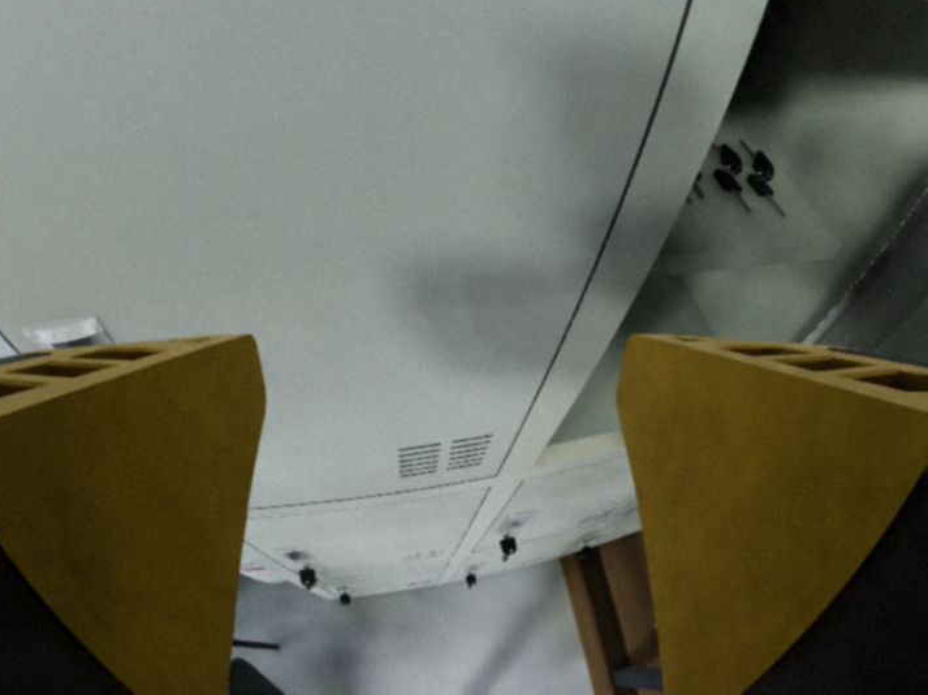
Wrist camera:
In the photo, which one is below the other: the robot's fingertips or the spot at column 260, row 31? The robot's fingertips
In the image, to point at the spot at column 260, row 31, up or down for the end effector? up
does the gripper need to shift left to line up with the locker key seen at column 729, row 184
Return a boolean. False
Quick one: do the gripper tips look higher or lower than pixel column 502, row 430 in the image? Higher
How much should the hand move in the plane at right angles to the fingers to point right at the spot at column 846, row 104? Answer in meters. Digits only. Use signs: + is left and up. -0.349, 0.083
